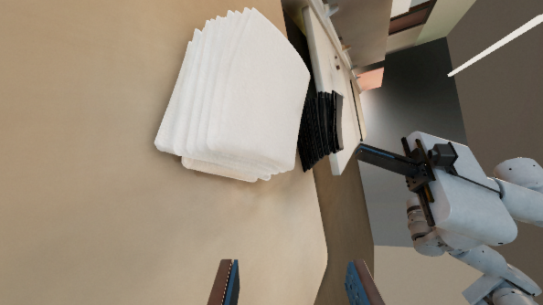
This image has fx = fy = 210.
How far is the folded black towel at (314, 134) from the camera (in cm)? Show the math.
True size ≈ 15.1 cm
Opposite edges: (310, 98), (317, 161)
Size in pixels = √((317 − 310)² + (161 − 98)²) = 63 px
Depth = focal length × true size ÷ size in pixels = 210 × 15.1 ÷ 63 = 50.3 cm
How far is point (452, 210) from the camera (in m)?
0.253
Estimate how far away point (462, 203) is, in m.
0.261
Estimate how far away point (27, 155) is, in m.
0.124
